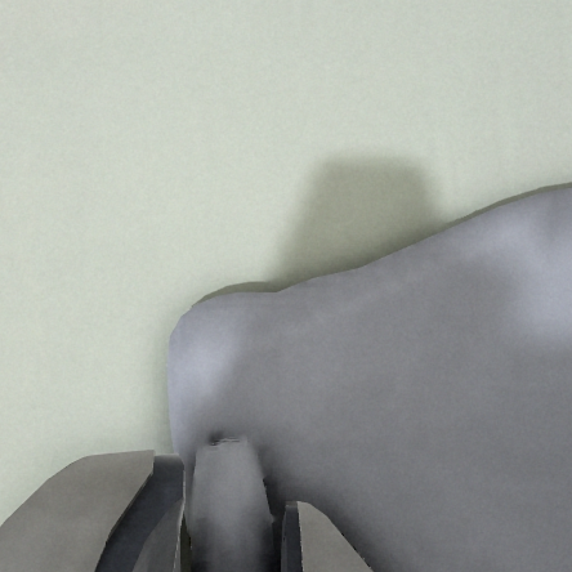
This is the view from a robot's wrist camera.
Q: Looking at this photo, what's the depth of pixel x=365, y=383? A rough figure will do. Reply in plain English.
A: From the viewpoint of this photo, pixel x=365, y=383 is 12 cm away.
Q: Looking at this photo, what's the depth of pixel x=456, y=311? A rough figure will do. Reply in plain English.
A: From the viewpoint of this photo, pixel x=456, y=311 is 12 cm away.
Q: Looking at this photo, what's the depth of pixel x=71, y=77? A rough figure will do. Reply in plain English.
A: From the viewpoint of this photo, pixel x=71, y=77 is 13 cm away.
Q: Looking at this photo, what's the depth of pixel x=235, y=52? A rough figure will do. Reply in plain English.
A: From the viewpoint of this photo, pixel x=235, y=52 is 13 cm away.
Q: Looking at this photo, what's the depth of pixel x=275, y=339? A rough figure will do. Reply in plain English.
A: From the viewpoint of this photo, pixel x=275, y=339 is 12 cm away.
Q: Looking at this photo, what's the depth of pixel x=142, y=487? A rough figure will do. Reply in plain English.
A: From the viewpoint of this photo, pixel x=142, y=487 is 8 cm away.
